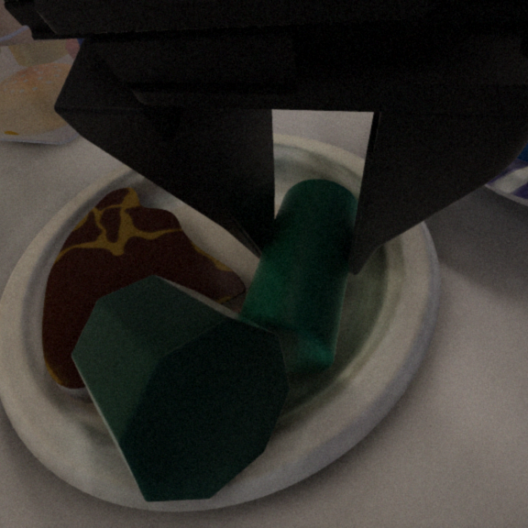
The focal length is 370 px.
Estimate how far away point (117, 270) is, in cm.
13.1
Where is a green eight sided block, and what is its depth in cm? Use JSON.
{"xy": [220, 387], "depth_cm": 7.6}
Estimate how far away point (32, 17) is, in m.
0.058
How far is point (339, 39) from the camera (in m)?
0.051
